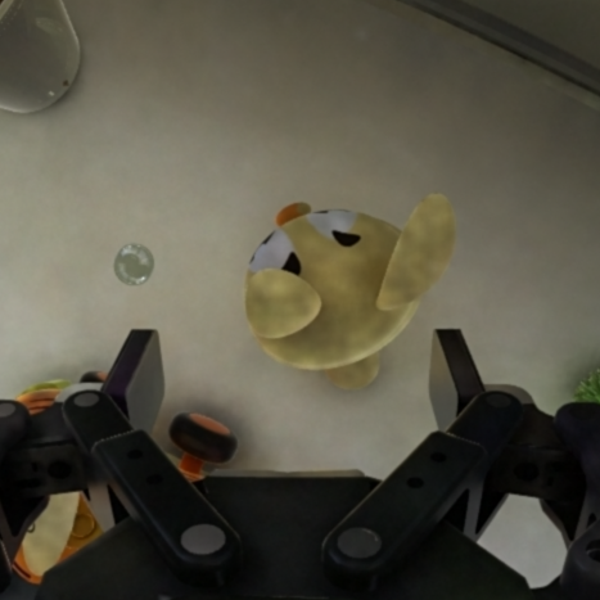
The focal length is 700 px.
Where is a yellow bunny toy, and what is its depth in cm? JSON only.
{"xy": [355, 270], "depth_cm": 19.9}
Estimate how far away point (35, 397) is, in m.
0.249
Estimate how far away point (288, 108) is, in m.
0.307
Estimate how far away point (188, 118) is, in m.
0.307
